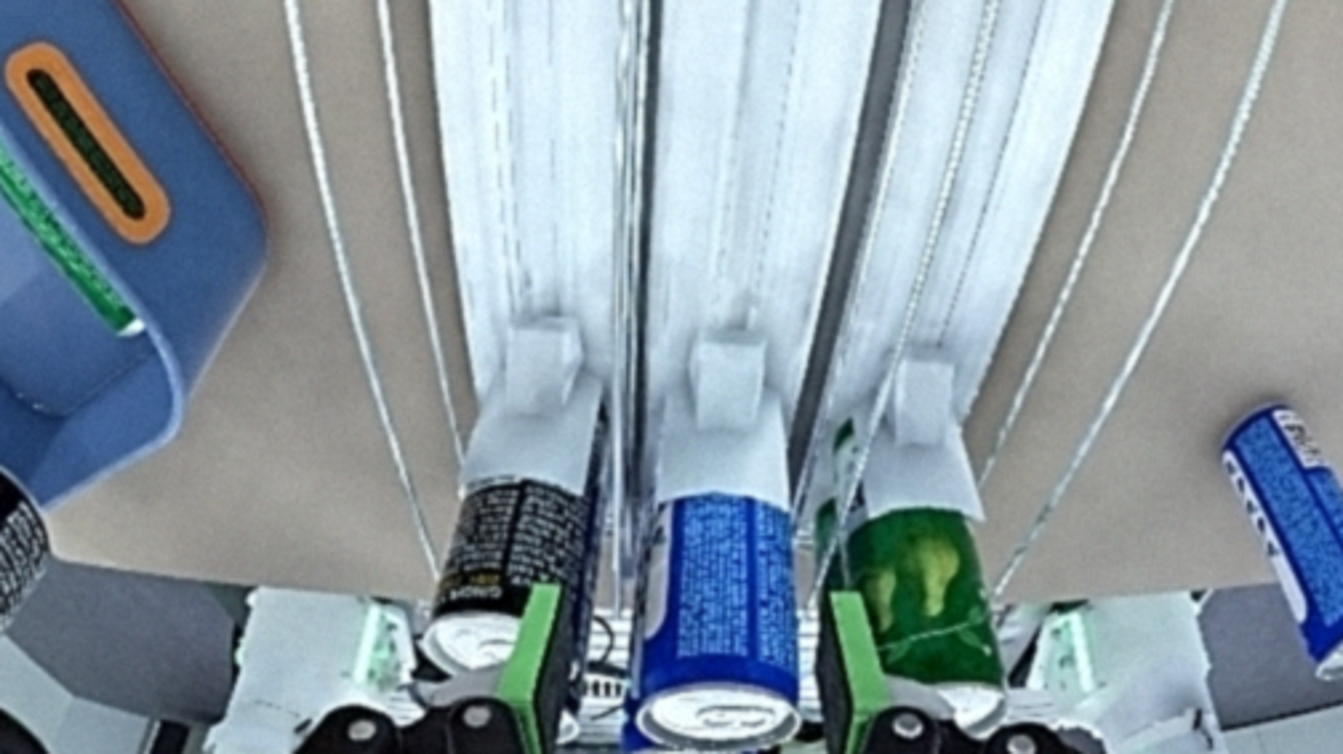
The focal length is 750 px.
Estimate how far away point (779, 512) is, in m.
0.261
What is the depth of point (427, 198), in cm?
25.7
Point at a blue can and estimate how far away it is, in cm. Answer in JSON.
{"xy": [688, 664], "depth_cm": 21.2}
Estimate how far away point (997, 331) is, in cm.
27.3
